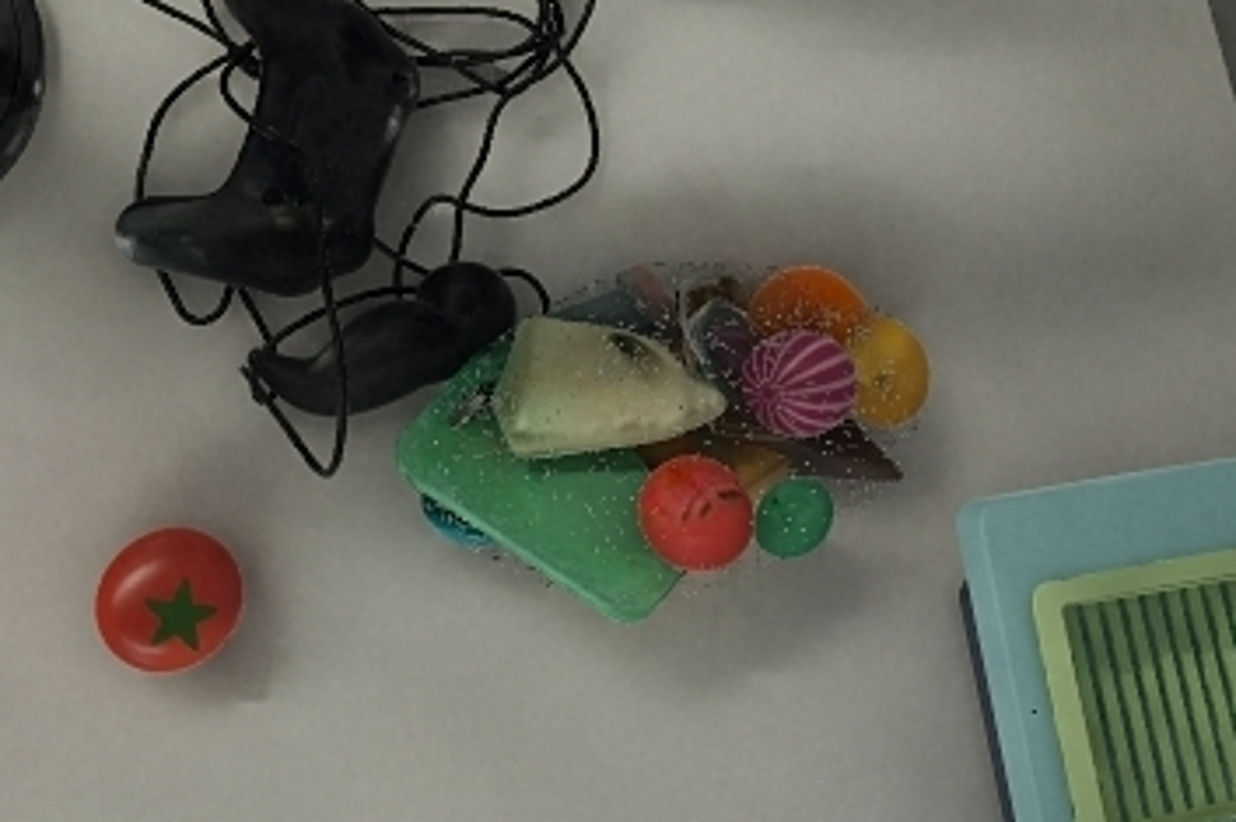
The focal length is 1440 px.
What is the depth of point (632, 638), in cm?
66.1
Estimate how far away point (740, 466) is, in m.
0.641
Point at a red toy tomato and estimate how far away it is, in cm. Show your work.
Pixel: (197, 589)
Edge pixels: (115, 655), (225, 546)
Size in the image = sqrt((225 - 115)**2 + (655 - 546)**2) = 155 px
Real size ~ 6.1 cm
Depth = focal length * real size / size in the image = 1440 * 6.1 / 155 = 56.7 cm
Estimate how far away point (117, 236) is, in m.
0.633
